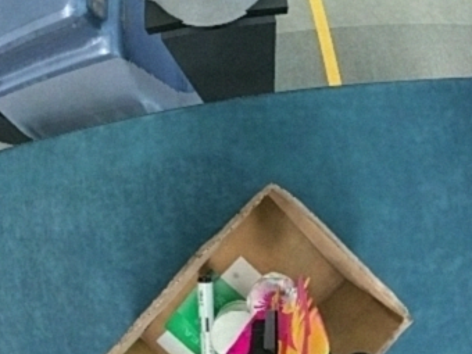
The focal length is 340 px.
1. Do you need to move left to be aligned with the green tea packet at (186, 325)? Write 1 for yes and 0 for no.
1
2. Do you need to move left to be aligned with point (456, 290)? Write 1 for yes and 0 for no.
0
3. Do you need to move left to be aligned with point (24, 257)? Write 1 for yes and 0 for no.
1
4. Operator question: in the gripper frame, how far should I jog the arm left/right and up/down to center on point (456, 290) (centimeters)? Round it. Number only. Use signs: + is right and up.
(22, -8)
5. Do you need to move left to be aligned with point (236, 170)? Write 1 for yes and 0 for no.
1
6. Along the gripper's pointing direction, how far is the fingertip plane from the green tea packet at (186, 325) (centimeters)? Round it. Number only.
15
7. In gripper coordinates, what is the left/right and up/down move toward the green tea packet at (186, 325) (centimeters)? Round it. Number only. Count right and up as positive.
(-10, -10)
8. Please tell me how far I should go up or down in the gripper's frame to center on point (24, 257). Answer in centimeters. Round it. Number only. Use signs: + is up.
-5
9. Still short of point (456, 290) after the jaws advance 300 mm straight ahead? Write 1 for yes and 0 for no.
0
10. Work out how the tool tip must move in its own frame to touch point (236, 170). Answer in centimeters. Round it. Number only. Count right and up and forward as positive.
(-4, 6, 21)
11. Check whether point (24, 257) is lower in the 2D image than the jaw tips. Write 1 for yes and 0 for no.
0
